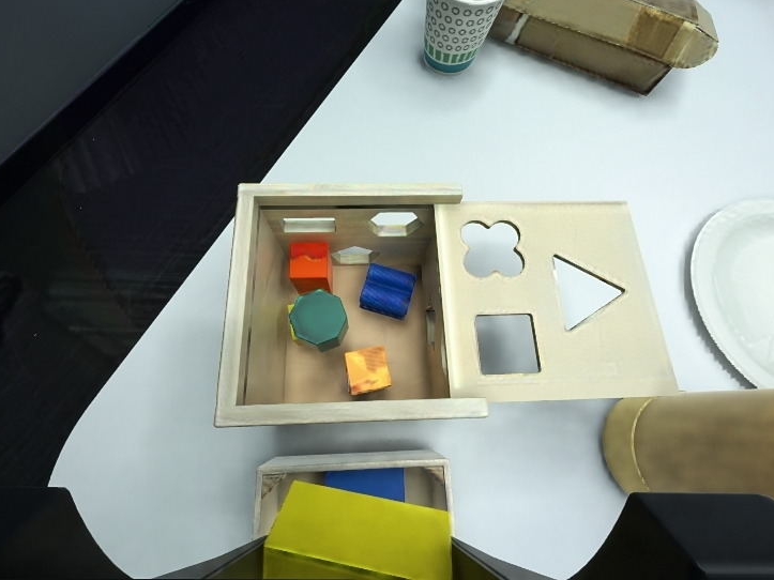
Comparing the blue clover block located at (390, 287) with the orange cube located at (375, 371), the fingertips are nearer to the orange cube.
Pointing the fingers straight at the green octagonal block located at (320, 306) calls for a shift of 31 mm left and 37 mm up.
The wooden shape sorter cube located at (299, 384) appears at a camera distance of 316 mm.
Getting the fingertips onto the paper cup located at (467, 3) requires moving 94 mm right, 276 mm up and 296 mm forward.
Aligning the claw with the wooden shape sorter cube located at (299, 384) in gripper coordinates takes 55 mm left and 42 mm down.
